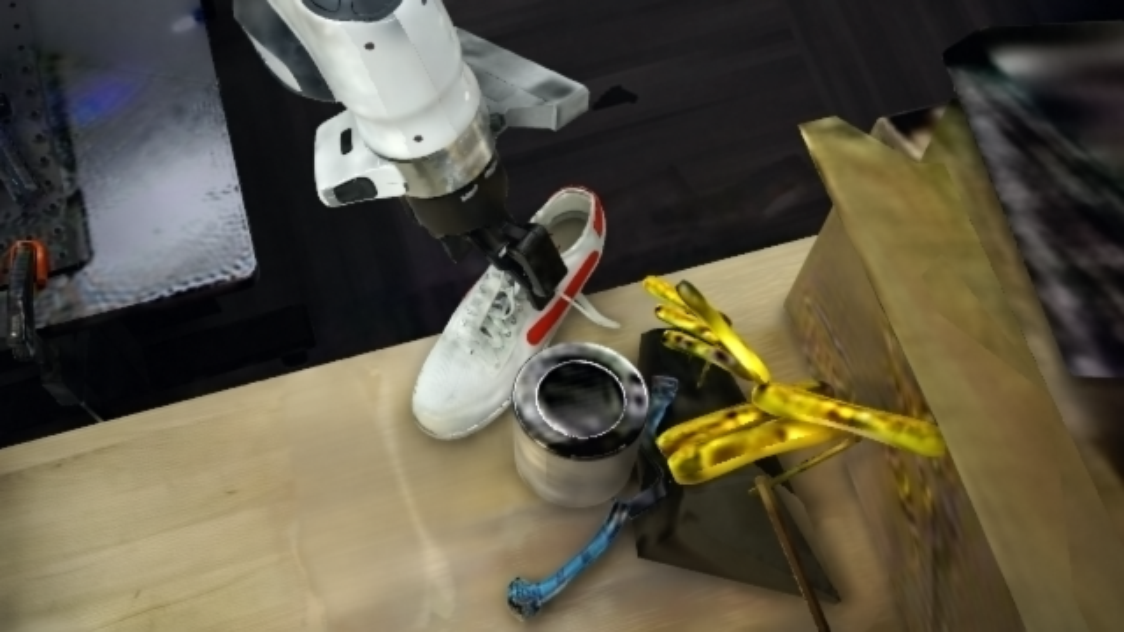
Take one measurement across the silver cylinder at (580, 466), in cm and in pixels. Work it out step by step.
Real span ~ 9.2 cm
Opposite edges: (514, 457), (630, 474)
Span in the image = sqrt((630 - 514)**2 + (474 - 457)**2) = 117 px
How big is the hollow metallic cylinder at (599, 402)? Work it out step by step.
Real span ~ 10.0 cm
Opposite edges: (511, 402), (649, 402)
Span in the image = 649 - 511 = 138 px
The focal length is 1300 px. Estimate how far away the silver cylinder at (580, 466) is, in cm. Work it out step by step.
Distance = focal length * real span / span in the image = 1300 * 9.2 / 117 = 102.2 cm
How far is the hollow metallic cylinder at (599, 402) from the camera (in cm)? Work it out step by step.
Distance = focal length * real span / span in the image = 1300 * 10.0 / 138 = 94.2 cm
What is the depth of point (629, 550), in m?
1.062
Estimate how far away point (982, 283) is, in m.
0.795
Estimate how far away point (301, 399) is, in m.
1.100
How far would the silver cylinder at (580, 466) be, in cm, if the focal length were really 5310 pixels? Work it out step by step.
Distance = focal length * real span / span in the image = 5310 * 9.2 / 117 = 417.5 cm
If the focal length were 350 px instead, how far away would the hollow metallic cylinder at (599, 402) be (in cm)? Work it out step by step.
Distance = focal length * real span / span in the image = 350 * 10.0 / 138 = 25.4 cm
